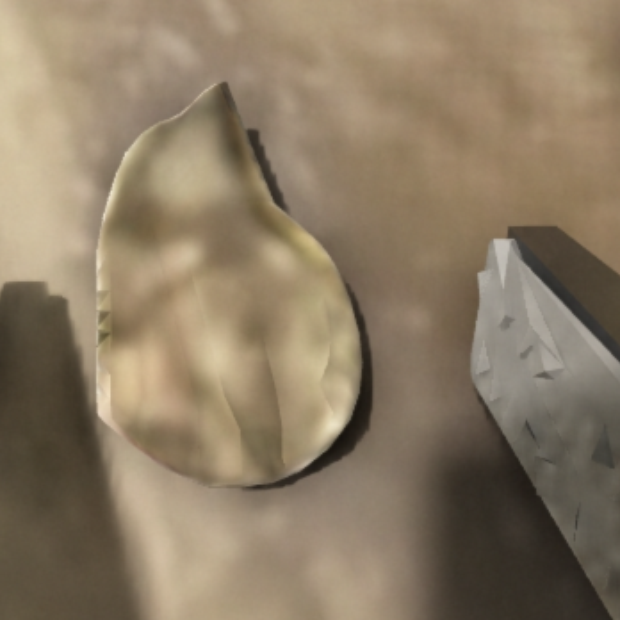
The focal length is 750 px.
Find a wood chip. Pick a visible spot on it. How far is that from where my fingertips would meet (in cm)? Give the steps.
Where the fingertips would meet: pixel (232, 311), depth ≈ 7.0 cm
Wood chip: pixel (193, 330), depth ≈ 6.9 cm
Ahead = object depth − fingertip depth = 6.9 − 7.0 = -0.1 cm
Right of the fingertips ≈ -0.4 cm
Down from the fingertips ≈ 0.2 cm
Distance = √(ahead² + right² + down²) = √((-0.1)² + (-0.4)² + 0.2²) = 0.5 cm
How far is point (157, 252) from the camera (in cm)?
7.6
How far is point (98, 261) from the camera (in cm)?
7.6
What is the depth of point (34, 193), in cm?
8.6
